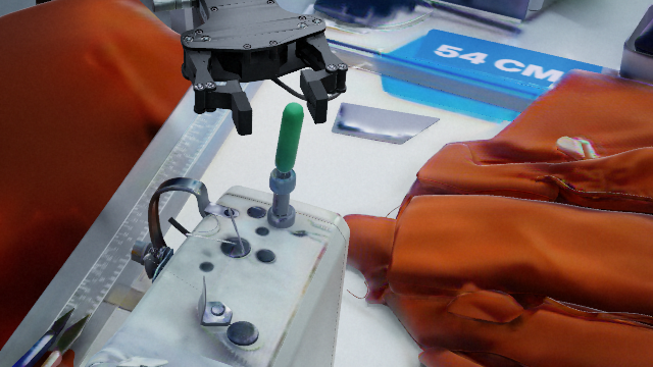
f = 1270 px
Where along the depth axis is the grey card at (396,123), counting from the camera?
The estimated depth of the grey card at (396,123) from the camera is 1228 mm.

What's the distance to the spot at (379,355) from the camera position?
The distance between the lens and the spot at (379,355) is 992 mm.

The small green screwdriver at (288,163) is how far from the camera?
The small green screwdriver at (288,163) lies at roughly 724 mm from the camera.

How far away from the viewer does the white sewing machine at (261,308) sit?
Measured from the camera, the white sewing machine at (261,308) is 710 mm away.

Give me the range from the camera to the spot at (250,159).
From the lens, the spot at (250,159) is about 1169 mm away.

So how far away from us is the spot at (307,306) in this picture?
Relative to the camera, the spot at (307,306) sits at a depth of 724 mm.

